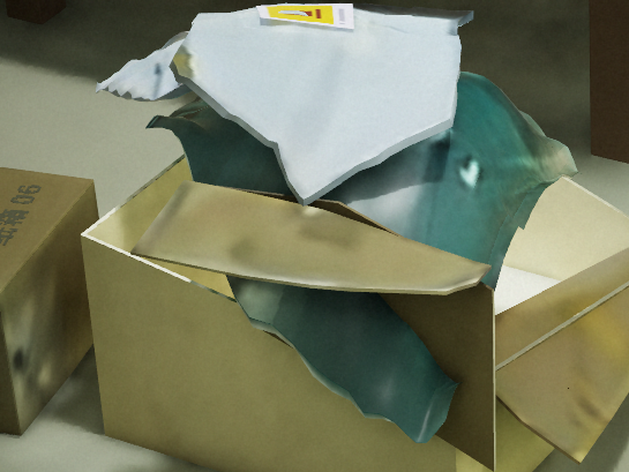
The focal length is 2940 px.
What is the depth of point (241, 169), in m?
2.46
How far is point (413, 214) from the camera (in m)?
2.42
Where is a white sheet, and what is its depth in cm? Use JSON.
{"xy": [386, 73], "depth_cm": 246.5}
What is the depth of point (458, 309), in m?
2.35
